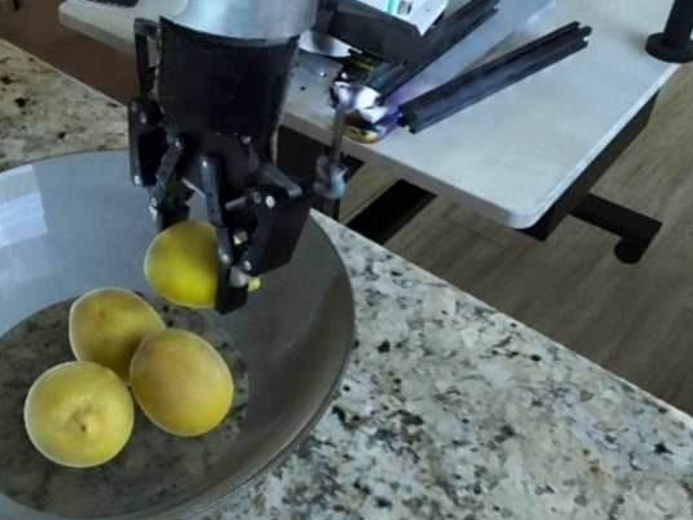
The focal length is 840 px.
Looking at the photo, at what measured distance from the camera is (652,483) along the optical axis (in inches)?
20.97

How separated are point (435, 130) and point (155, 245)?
1.565 feet

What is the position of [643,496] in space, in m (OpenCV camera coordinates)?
(0.173, 0.138, 0.525)

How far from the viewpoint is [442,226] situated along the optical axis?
215.3cm

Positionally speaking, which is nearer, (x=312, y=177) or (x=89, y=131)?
(x=89, y=131)

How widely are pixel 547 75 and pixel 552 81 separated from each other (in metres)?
0.015

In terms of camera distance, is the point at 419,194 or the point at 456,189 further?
the point at 419,194

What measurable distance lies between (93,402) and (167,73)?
0.186 metres

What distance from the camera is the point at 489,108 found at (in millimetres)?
951

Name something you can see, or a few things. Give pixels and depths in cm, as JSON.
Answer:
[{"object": "yellow lemon", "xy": [189, 243], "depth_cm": 49.6}]

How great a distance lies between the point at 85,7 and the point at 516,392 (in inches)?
31.66

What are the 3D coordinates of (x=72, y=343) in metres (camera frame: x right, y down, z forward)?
(-0.173, 0.053, 0.518)

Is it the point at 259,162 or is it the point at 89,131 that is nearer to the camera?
the point at 259,162

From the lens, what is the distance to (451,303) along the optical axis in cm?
63.2

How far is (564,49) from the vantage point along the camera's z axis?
1018 millimetres

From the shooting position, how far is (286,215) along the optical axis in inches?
17.35

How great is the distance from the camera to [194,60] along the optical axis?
16.14 inches

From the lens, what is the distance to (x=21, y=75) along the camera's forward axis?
32.68 inches
